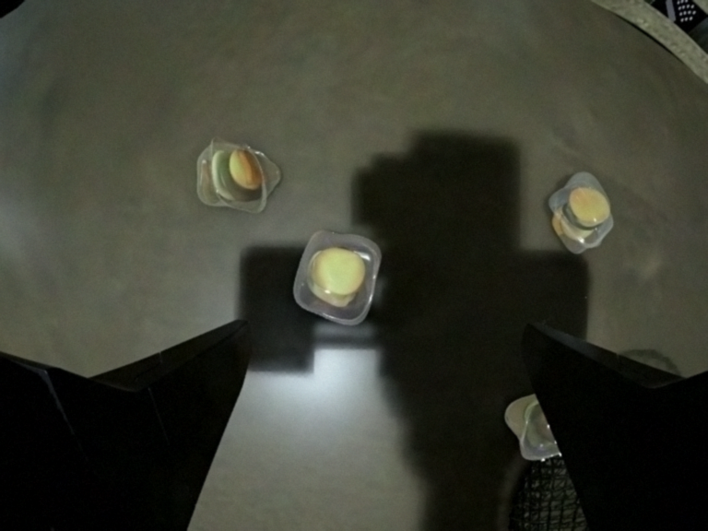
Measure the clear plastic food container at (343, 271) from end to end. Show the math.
True size ≈ 4.4 cm
Edge pixels: (324, 318), (350, 234)
Size in pixels = √((350 − 324)² + (318 − 234)²) = 88 px
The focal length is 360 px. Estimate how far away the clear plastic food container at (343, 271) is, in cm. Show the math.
Distance = focal length × true size / size in pixels = 360 × 4.4 / 88 = 18.0 cm
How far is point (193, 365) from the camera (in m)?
0.073
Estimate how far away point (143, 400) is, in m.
0.056
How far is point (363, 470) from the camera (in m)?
0.188
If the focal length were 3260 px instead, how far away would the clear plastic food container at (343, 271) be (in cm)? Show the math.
Distance = focal length × true size / size in pixels = 3260 × 4.4 / 88 = 163.0 cm
